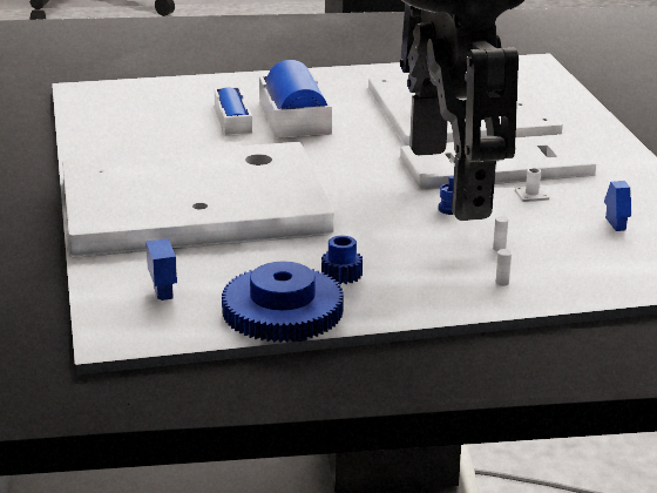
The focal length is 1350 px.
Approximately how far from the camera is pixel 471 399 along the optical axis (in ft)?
2.10

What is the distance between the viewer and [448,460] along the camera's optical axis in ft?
4.90

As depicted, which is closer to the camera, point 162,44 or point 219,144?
point 219,144

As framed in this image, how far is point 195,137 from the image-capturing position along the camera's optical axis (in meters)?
0.90

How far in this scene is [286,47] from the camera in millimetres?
1080

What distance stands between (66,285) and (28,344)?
61 mm

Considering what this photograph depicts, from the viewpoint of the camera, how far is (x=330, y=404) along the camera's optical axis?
637 mm

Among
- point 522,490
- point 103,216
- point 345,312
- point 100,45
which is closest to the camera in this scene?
point 345,312

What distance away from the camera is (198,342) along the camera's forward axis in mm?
673

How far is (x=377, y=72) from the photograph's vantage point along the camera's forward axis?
3.331 feet

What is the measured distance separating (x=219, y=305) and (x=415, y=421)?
129mm

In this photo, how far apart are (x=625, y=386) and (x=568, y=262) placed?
116 millimetres

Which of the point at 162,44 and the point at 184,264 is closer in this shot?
the point at 184,264

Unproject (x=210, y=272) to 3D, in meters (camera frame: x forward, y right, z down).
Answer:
(0.736, -0.064, 0.014)

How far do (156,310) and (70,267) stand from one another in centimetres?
6.9

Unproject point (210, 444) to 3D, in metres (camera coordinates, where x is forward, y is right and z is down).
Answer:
(0.633, -0.055, 0.093)

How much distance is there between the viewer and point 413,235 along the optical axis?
778 mm
